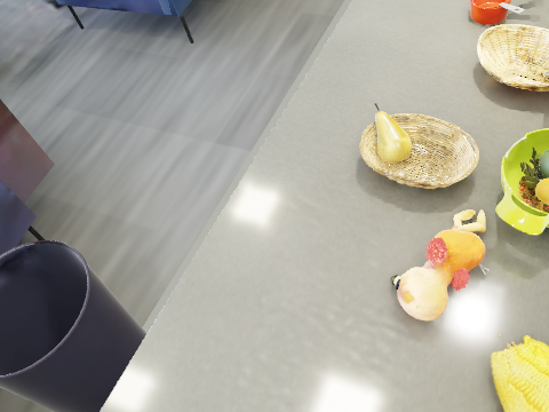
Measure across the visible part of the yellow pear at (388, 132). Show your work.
Physical span ≈ 5.2 cm
Endpoints: (377, 133), (404, 131)
Span in the image = sqrt((404 - 377)^2 + (133 - 131)^2) = 27 px
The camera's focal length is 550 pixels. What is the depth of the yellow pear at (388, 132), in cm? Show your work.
Distance = focal length * physical span / span in the image = 550 * 5.2 / 27 = 105.9 cm
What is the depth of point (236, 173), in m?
2.381
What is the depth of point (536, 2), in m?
1.299
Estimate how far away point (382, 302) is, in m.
0.915
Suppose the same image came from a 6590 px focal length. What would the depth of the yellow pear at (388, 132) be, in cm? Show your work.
Distance = focal length * physical span / span in the image = 6590 * 5.2 / 27 = 1269.2 cm
